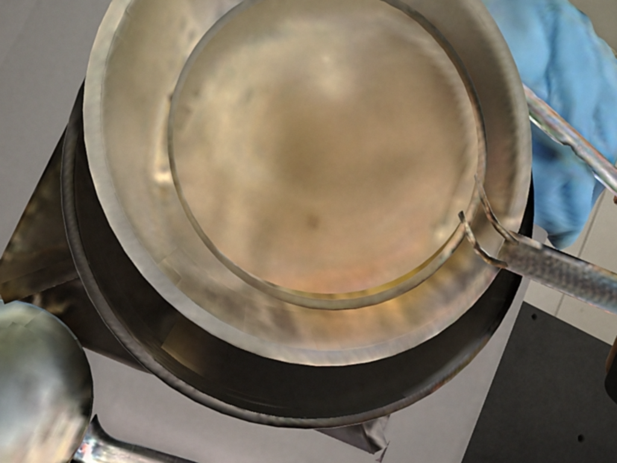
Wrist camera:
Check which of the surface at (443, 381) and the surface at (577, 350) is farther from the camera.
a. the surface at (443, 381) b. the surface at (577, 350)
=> b.
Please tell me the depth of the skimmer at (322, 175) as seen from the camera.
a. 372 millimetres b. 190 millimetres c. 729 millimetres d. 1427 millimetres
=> a.
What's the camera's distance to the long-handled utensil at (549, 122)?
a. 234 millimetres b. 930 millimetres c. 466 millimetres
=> c.
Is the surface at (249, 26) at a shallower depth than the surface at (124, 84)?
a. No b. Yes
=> a.
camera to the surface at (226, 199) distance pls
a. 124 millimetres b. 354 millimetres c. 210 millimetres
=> b.
